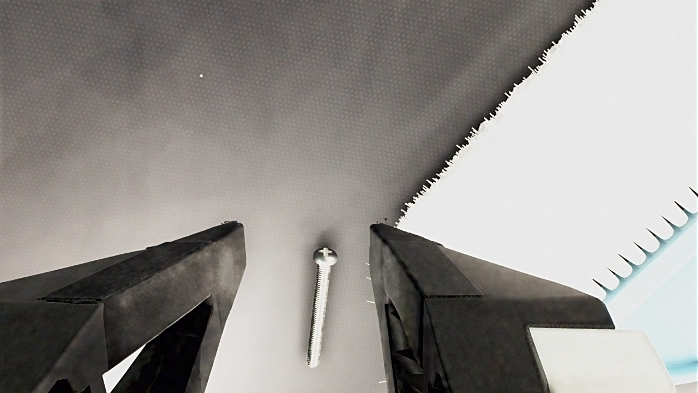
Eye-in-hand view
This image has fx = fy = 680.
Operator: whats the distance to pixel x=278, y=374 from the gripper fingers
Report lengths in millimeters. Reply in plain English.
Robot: Distance is 75 mm.
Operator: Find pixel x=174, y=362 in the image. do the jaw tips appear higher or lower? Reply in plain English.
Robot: In the image, the jaw tips appear higher than pixel x=174, y=362.
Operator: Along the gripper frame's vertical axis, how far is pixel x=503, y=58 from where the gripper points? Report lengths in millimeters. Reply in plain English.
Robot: The gripper should go 36 mm up.
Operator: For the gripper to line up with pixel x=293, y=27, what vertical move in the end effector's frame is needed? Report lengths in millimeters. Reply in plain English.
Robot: Target offset 44 mm up.
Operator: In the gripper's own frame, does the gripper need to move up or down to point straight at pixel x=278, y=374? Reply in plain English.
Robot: Move the gripper down.
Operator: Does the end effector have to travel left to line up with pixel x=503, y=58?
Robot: Nope.
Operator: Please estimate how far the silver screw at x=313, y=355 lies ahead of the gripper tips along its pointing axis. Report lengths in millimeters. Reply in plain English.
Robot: 28 mm in the pointing direction.
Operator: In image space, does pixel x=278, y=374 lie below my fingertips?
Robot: Yep.
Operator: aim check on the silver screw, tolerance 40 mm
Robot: Nope.
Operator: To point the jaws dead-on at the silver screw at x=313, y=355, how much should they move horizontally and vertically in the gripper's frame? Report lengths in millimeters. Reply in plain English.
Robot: Go 1 mm left and 56 mm down.
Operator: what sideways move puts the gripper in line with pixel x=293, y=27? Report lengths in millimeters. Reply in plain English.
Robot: Looks like 4 mm left.
